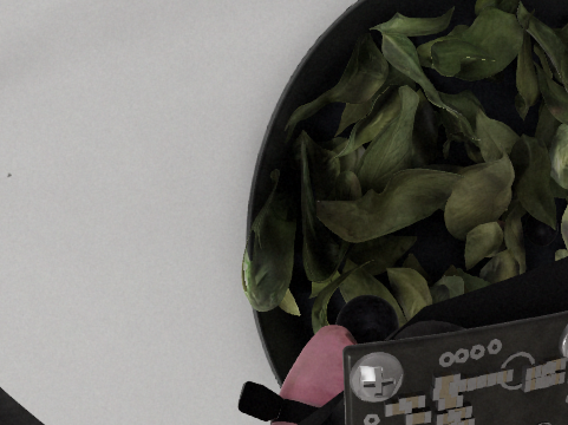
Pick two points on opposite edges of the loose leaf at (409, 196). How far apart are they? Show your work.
Physical size ~ 4.7 cm
Edge pixels: (327, 226), (465, 176)
Apparent size = sqrt((465 - 327)**2 + (226 - 176)**2) = 147 px
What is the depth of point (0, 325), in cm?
16.5
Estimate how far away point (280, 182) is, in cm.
16.2
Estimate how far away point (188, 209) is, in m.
0.172
